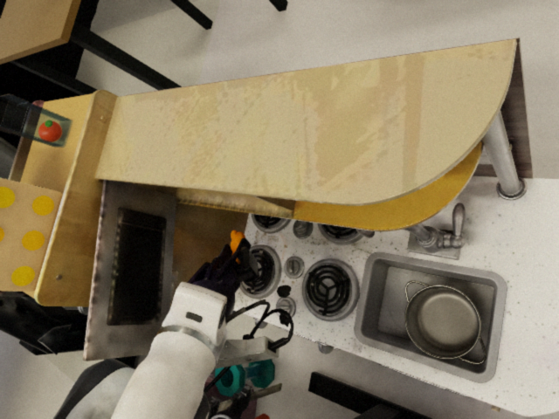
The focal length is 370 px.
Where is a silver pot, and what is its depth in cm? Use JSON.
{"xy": [444, 329], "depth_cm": 72.9}
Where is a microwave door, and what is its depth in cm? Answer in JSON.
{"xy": [132, 242], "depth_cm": 68.4}
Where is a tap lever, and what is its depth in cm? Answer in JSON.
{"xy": [458, 227], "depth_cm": 64.3}
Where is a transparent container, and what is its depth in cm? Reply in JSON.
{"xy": [18, 117], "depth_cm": 64.2}
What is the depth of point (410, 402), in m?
1.189
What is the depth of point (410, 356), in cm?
69.0
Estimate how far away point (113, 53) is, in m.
1.246
